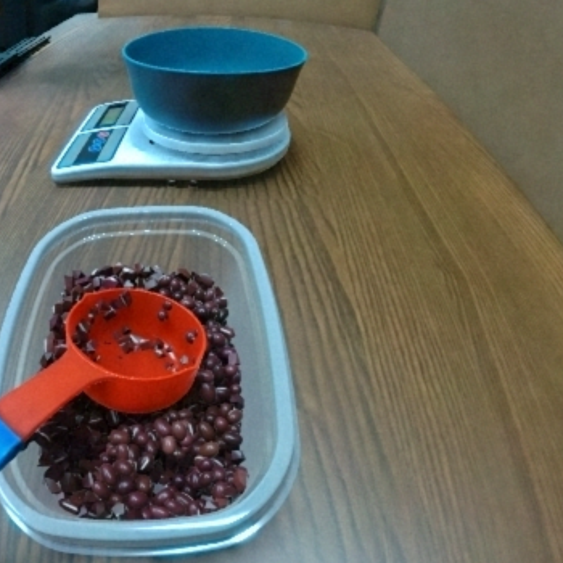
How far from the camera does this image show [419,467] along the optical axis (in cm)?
20.4

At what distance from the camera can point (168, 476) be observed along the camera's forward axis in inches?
6.62

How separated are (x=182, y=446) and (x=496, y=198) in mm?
411

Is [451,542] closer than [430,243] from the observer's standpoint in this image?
Yes

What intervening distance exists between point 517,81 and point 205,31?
38.6 centimetres

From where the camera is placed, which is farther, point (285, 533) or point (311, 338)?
point (311, 338)

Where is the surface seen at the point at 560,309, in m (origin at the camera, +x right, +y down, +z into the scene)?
(0.238, 0.024, 0.306)

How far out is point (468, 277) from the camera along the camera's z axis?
0.319 meters

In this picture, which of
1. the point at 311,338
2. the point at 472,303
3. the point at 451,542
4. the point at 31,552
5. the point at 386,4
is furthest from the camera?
the point at 386,4

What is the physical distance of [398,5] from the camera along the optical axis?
82.2 centimetres

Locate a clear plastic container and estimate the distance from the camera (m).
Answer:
[246,303], 0.191 m

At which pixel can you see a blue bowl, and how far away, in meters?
(222, 102), 0.307 meters

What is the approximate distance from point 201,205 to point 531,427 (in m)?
0.297

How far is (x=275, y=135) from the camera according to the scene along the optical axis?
36.8cm

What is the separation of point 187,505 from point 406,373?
0.503ft

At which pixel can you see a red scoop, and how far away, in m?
[110,375], 0.152 m

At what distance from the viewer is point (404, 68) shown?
75.4 cm

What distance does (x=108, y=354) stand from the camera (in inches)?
7.85

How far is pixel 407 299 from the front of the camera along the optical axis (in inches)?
11.52

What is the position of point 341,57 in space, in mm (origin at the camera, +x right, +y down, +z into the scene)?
(111, -436, 737)
